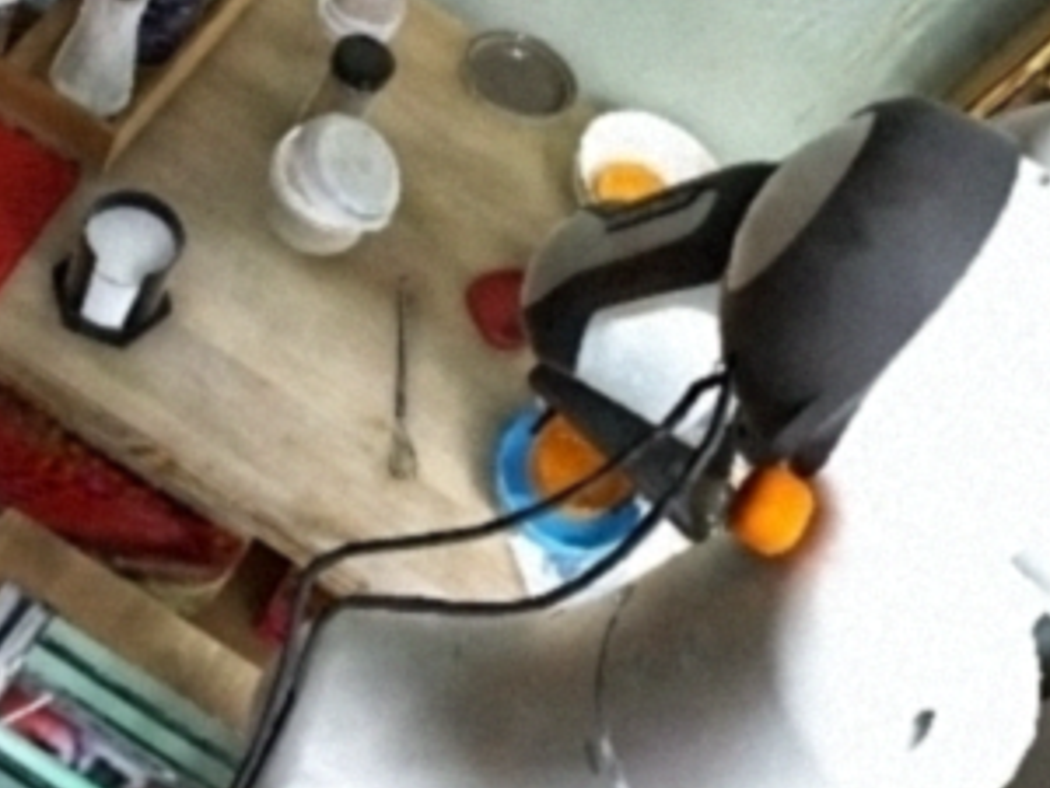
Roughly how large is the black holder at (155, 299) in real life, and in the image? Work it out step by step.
Actual size ≈ 11.1 cm
Edge pixels: (101, 342), (132, 189)
Size in the image = √((132 - 101)² + (342 - 189)²) = 156 px
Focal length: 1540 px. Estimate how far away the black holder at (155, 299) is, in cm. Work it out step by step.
Distance = focal length · actual size / size in the image = 1540 · 11.1 / 156 = 109.6 cm
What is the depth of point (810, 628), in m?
0.419
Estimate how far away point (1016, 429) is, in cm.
40.4
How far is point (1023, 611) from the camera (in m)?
0.426
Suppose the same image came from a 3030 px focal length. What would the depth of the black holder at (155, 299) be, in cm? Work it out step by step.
Distance = focal length · actual size / size in the image = 3030 · 11.1 / 156 = 215.6 cm
